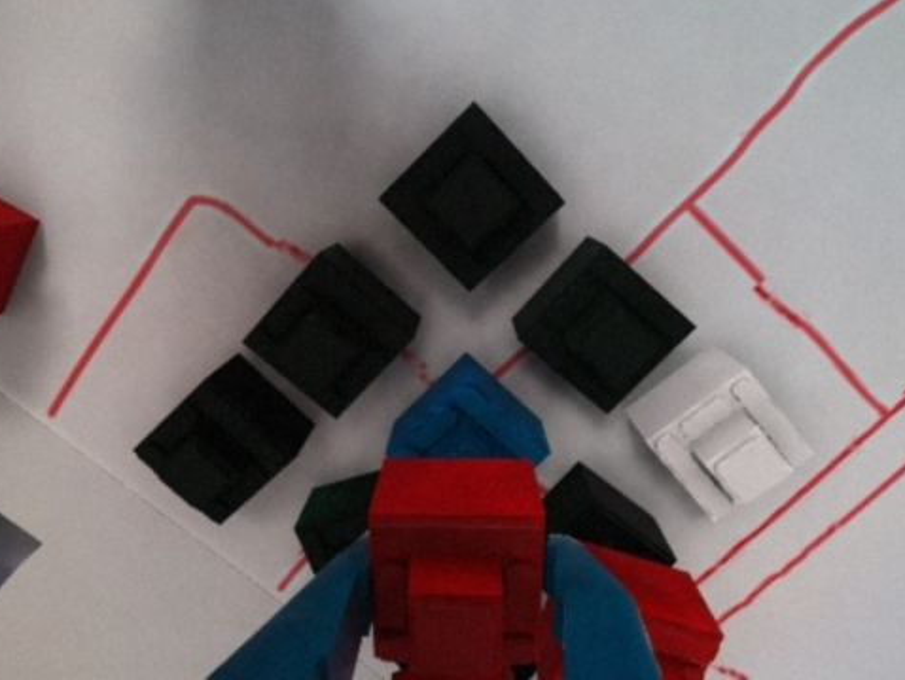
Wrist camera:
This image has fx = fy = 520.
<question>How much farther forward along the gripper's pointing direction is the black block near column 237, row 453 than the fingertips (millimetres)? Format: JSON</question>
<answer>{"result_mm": 27}</answer>
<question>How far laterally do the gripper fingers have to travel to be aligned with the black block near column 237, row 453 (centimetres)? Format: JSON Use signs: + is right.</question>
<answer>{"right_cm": -5.8}</answer>
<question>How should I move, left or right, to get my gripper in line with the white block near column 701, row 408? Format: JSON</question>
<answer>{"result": "right"}</answer>
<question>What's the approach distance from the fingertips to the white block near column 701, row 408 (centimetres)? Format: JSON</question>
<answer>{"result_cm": 2.7}</answer>
